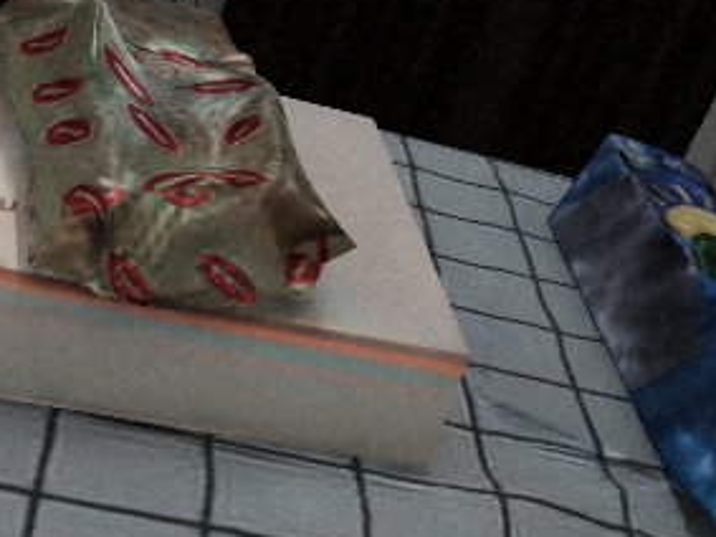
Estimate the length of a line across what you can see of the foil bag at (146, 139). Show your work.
True span ~ 8.2 cm
Edge pixels: (28, 161), (285, 114)
Span in pixels = sqrt((285 - 28)**2 + (161 - 114)**2) = 261 px
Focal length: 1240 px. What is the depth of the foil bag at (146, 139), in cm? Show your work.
Depth = focal length * true span / span in pixels = 1240 * 8.2 / 261 = 39.0 cm
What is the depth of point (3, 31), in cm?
44.3
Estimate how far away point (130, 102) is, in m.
0.389
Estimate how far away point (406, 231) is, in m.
0.446
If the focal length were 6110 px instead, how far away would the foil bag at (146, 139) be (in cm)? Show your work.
Depth = focal length * true span / span in pixels = 6110 * 8.2 / 261 = 192.0 cm
